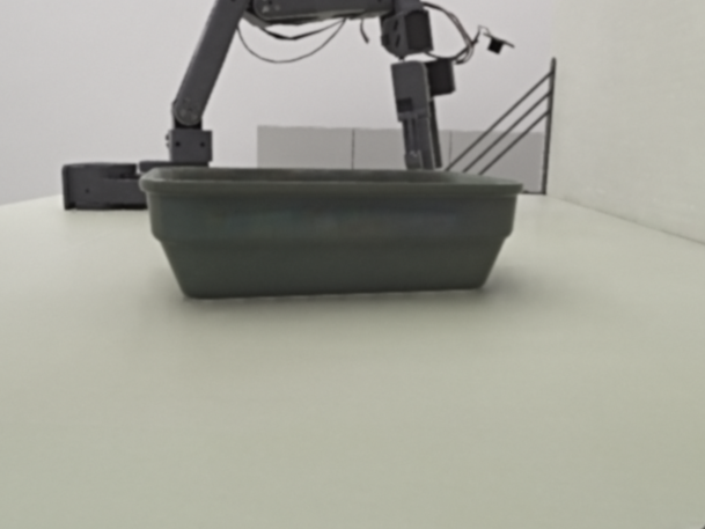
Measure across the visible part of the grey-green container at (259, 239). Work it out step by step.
Real size ≈ 15.3 cm
Edges: (151, 233), (511, 233)
Size in pixels = 511 − 151 = 360 px
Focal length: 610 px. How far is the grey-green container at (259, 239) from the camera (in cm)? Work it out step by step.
Depth = focal length × real size / size in pixels = 610 × 15.3 / 360 = 25.9 cm
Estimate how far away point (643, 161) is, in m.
0.53
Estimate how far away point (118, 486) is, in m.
0.12
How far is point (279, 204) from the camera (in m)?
0.24
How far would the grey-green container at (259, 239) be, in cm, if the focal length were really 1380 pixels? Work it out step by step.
Depth = focal length × real size / size in pixels = 1380 × 15.3 / 360 = 58.6 cm
